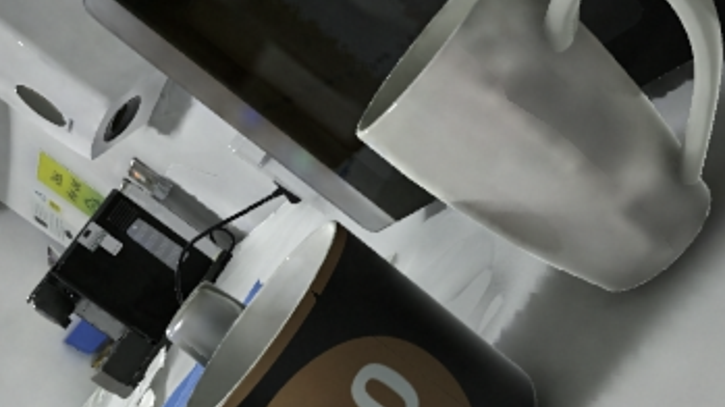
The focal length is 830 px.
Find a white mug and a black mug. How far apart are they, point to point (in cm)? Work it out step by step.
White mug: at (509, 55), depth ≈ 23.6 cm
Black mug: at (310, 389), depth ≈ 24.9 cm
Difference in the image plane ≈ 11.1 cm
Depth difference = 24.9 − 23.6 = 1.3 cm
Straight-line distance = √(difference in the image plane² + depth difference²) = √(11.1² + 1.3²) = 11.2 cm
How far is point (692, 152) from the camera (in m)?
0.248
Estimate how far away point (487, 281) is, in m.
0.394
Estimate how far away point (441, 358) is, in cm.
26.4
